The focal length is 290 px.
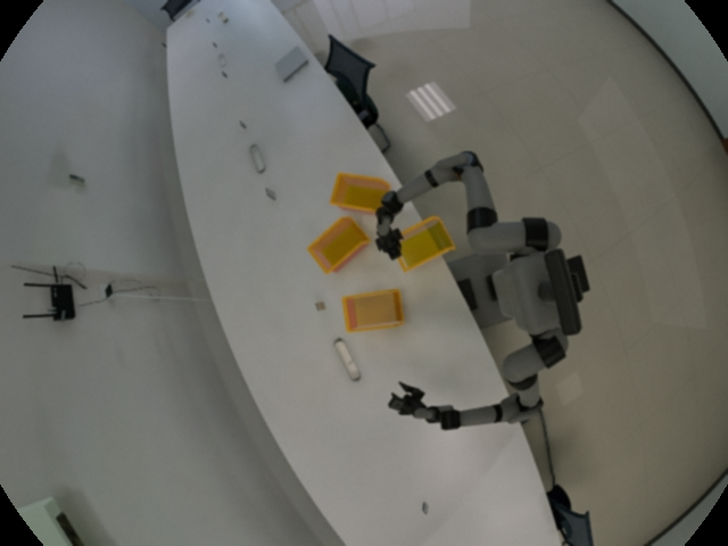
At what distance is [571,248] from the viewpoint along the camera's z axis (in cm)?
174.2

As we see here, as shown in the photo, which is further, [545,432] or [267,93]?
[545,432]

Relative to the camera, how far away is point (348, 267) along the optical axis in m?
1.318

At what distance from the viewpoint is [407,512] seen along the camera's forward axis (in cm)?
115.7

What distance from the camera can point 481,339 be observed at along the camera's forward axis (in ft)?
3.811

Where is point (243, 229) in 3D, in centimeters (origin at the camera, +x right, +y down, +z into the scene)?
(-65.0, -23.7, 146.7)

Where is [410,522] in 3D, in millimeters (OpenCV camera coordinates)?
(249, 1352, 1147)

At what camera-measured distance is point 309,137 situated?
1.418 meters

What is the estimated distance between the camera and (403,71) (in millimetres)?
2126

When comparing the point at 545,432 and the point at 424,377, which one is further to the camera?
the point at 545,432

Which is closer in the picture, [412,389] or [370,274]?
[412,389]

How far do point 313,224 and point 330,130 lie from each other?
0.522 metres

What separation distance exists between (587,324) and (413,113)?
2127mm

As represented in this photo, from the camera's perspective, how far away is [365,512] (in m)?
1.206

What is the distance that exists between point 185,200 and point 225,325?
870 mm

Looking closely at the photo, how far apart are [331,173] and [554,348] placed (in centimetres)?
121.0

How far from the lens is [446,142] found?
6.578ft
